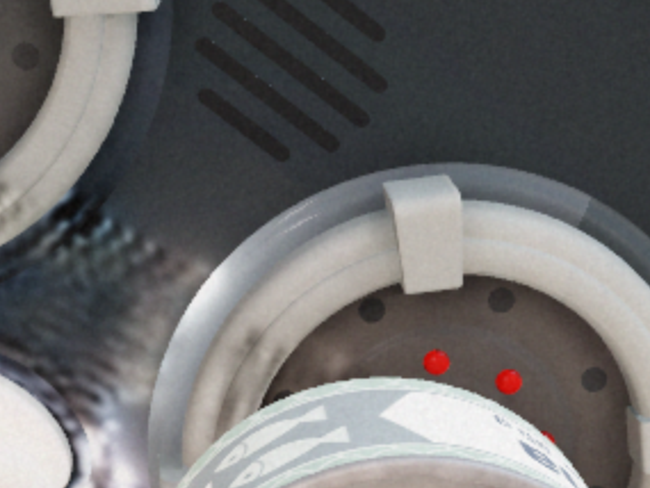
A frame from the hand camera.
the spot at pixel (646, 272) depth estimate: 23.1 cm.
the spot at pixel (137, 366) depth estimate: 22.8 cm.
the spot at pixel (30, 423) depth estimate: 22.4 cm.
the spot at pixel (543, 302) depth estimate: 23.0 cm.
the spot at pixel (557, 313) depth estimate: 23.0 cm.
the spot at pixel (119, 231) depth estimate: 22.2 cm.
